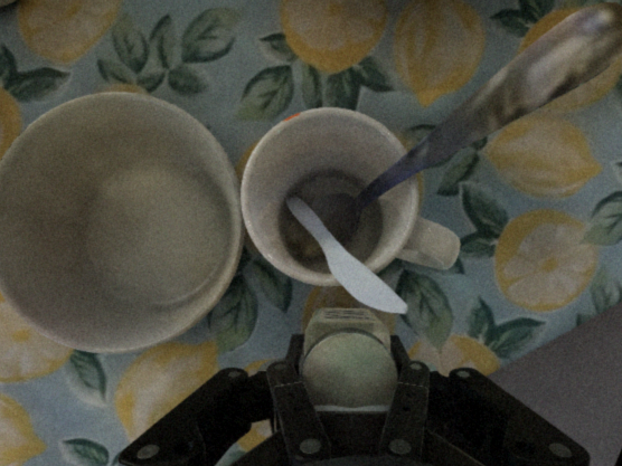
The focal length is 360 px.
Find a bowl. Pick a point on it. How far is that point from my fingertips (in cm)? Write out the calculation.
Where the fingertips would meet: at (345, 348), depth ~ 20.5 cm
Bowl: at (137, 209), depth ~ 25.7 cm
Ahead = object depth - fingertip depth = 25.7 - 20.5 = 5.2 cm
Right of the fingertips ~ -14.6 cm
Down from the fingertips ~ -8.7 cm
Total distance = sqrt(ahead**2 + right**2 + down**2) = sqrt(5.2**2 + (-14.6)**2 + (-8.7)**2) = 17.8 cm
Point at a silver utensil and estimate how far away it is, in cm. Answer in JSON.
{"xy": [538, 86], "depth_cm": 11.3}
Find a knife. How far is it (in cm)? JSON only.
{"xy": [386, 301], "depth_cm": 14.0}
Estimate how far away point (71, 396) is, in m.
0.260
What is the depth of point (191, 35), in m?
0.266
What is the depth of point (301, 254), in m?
0.253
